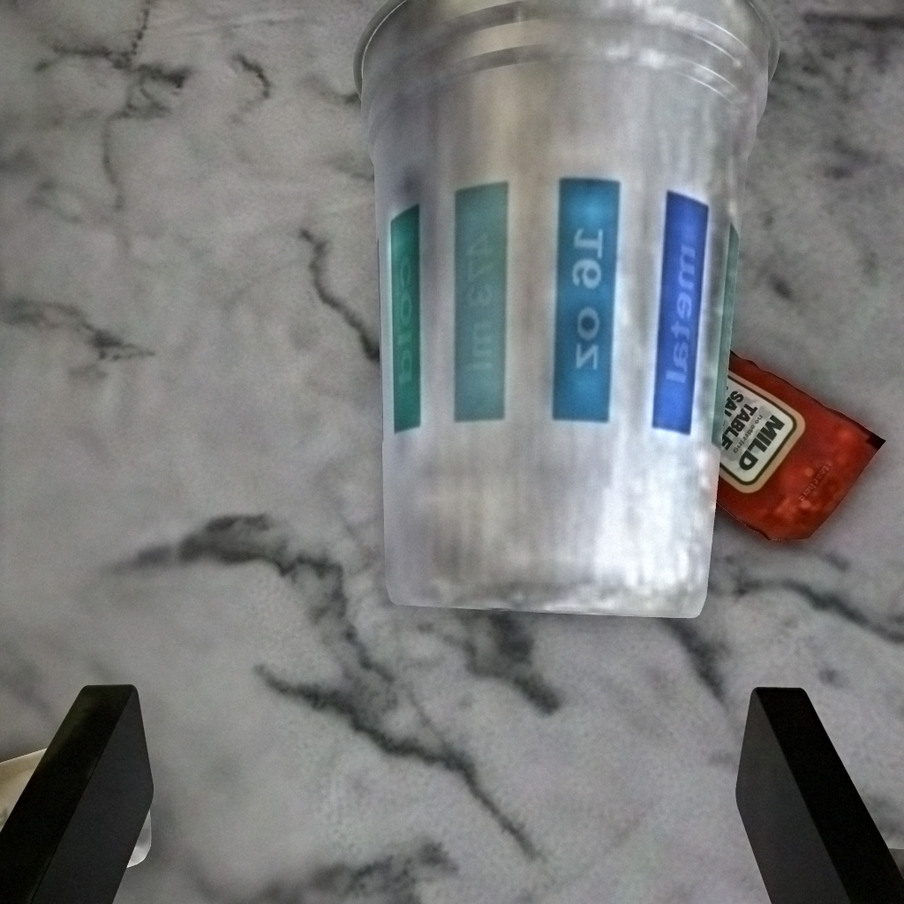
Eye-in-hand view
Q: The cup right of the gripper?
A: Yep
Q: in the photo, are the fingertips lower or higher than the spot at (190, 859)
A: Higher
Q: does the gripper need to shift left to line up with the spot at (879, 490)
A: Nope
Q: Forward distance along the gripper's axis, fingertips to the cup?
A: Roughly 5.4 cm
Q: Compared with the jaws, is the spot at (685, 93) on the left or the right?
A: Right
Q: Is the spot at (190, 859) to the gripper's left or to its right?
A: Left
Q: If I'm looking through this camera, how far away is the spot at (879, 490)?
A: Roughly 24.4 cm
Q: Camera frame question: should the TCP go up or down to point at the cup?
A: Up
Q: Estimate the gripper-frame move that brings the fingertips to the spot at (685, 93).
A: 4.6 cm right / 7.9 cm up / 7.6 cm forward
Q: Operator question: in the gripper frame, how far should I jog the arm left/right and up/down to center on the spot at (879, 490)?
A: 11.1 cm right / 1.8 cm down
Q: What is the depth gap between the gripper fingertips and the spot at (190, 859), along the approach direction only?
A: Roughly 4.0 cm
